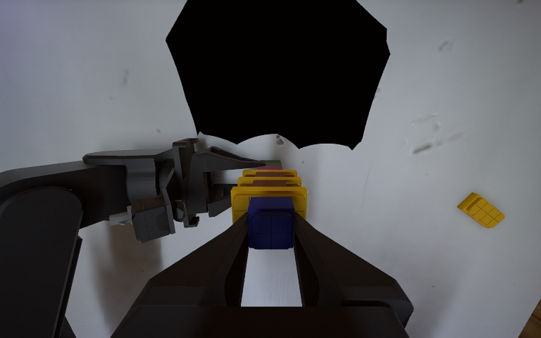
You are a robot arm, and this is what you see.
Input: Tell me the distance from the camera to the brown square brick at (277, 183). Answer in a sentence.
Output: Measured from the camera, the brown square brick at (277, 183) is 15.8 cm away.
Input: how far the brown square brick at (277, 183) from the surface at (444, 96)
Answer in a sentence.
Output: The direct distance between the brown square brick at (277, 183) and the surface at (444, 96) works out to 27.5 cm.
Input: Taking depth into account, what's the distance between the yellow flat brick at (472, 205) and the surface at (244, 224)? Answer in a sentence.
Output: A string stretched from the yellow flat brick at (472, 205) to the surface at (244, 224) would measure 37.3 cm.
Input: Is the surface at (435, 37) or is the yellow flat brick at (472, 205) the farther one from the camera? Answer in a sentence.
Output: As for the surface at (435, 37) and the yellow flat brick at (472, 205), the farther away is the yellow flat brick at (472, 205).
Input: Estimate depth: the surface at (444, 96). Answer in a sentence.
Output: The camera is separated from the surface at (444, 96) by 23.7 cm.
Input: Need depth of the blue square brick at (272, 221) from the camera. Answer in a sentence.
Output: Measured from the camera, the blue square brick at (272, 221) is 11.1 cm away.
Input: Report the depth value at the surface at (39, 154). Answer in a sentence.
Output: The scene depth at the surface at (39, 154) is 25.9 cm.
